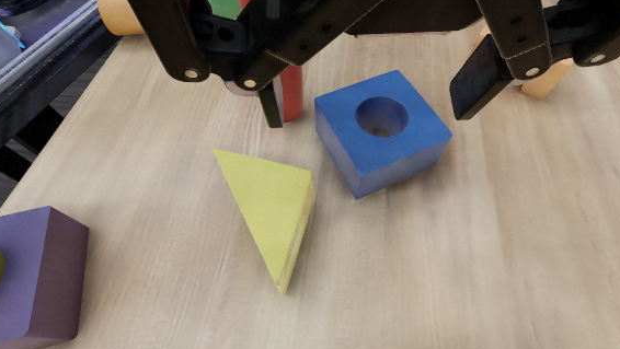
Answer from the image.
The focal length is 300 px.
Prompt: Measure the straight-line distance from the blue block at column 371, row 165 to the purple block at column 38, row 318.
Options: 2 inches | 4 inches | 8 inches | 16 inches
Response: 8 inches

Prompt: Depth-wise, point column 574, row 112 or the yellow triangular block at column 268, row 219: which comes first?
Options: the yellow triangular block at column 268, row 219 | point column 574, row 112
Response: the yellow triangular block at column 268, row 219

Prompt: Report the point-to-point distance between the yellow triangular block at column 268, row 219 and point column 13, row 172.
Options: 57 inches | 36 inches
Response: 57 inches

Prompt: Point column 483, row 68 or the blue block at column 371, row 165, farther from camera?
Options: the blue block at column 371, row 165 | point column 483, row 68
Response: the blue block at column 371, row 165

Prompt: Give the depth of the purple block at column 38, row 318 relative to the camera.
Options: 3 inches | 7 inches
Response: 7 inches

